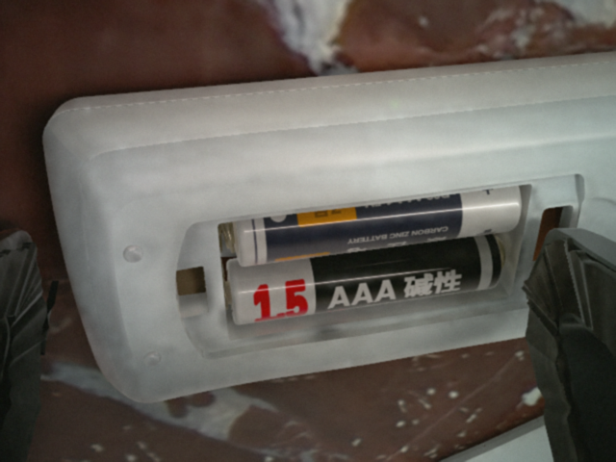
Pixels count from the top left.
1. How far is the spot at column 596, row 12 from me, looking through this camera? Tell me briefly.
4.4 inches from the camera.
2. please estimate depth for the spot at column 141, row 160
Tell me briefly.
Depth: 3.5 inches.
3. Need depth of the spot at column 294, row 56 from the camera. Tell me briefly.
That's 4.2 inches.
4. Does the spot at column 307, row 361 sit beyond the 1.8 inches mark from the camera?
Yes.
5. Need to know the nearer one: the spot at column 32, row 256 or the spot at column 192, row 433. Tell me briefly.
The spot at column 32, row 256.
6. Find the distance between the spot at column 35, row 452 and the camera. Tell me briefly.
5.5 inches from the camera.
